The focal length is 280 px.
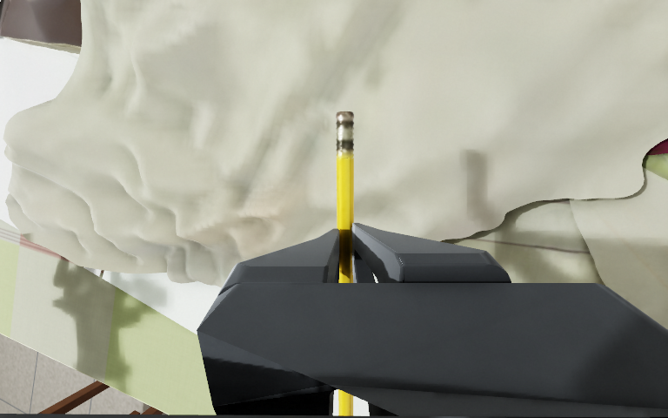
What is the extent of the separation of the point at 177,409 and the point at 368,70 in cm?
39.5

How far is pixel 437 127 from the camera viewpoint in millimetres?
184

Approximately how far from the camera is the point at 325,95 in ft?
0.731

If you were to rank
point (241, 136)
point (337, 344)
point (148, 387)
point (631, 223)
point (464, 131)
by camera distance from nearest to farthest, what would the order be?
point (337, 344) < point (464, 131) < point (631, 223) < point (241, 136) < point (148, 387)

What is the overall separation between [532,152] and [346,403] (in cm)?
19.0

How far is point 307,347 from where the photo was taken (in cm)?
4.0

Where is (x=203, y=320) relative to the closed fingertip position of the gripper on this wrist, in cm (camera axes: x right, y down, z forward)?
(-2.5, 0.3, -8.7)

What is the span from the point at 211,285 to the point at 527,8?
1.168 ft

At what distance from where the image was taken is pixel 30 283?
0.370 m

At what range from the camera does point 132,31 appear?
268mm

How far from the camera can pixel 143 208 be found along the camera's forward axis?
0.969 ft

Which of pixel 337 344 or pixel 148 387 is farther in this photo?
pixel 148 387

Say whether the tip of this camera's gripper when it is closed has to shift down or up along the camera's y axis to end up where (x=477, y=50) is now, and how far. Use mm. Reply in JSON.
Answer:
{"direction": "up", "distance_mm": 125}

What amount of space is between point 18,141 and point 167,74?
154 mm

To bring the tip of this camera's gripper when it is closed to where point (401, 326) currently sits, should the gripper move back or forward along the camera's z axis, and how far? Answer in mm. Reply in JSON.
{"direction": "back", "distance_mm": 86}

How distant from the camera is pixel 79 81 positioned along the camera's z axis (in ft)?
0.953

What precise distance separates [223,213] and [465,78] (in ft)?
0.728

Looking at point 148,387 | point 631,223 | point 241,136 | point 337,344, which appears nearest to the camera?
point 337,344

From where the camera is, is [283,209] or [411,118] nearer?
[411,118]

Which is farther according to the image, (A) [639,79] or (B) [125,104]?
(B) [125,104]

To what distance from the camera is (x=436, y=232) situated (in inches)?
7.93

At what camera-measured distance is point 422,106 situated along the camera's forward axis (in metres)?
0.192

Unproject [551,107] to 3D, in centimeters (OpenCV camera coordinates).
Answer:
(14.1, -6.6, 18.2)

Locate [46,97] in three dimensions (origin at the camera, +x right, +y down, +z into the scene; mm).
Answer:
(-367, -141, 357)

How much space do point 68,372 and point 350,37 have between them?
200.9 cm

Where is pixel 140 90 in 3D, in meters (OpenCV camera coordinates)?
(-0.190, -0.116, 0.274)

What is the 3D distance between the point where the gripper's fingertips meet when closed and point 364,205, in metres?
0.092
